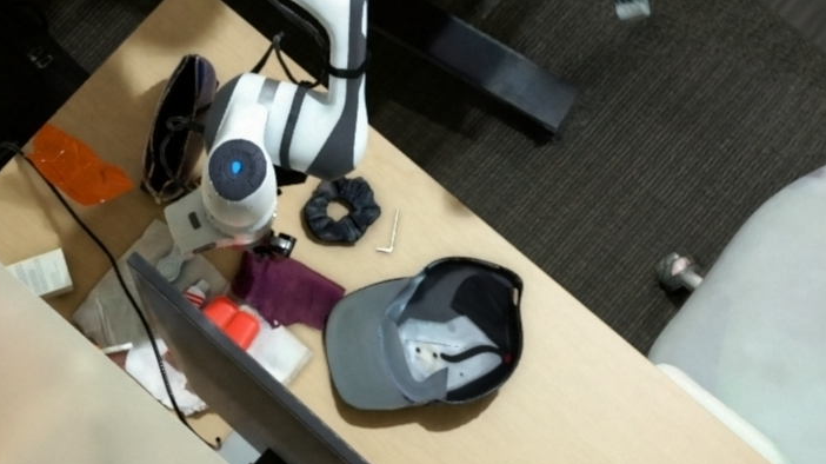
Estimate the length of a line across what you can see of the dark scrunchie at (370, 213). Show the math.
Real span ≈ 10.0 cm
Opposite edges: (303, 209), (381, 209)
Span in pixels = 381 − 303 = 78 px
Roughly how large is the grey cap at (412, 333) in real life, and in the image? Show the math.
Real span ≈ 25.2 cm
Opposite edges: (324, 339), (522, 327)
Span in pixels = √((522 − 324)² + (339 − 327)²) = 198 px
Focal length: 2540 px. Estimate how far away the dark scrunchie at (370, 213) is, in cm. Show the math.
Distance from the camera = focal length × real span / span in pixels = 2540 × 10.0 / 78 = 325.6 cm
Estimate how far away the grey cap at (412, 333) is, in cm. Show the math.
Distance from the camera = focal length × real span / span in pixels = 2540 × 25.2 / 198 = 323.3 cm
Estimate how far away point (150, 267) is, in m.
2.749
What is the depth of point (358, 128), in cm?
294.1
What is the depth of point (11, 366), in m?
2.466
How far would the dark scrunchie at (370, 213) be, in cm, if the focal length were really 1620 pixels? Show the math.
Distance from the camera = focal length × real span / span in pixels = 1620 × 10.0 / 78 = 207.7 cm
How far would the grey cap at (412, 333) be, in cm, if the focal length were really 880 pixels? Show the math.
Distance from the camera = focal length × real span / span in pixels = 880 × 25.2 / 198 = 112.0 cm
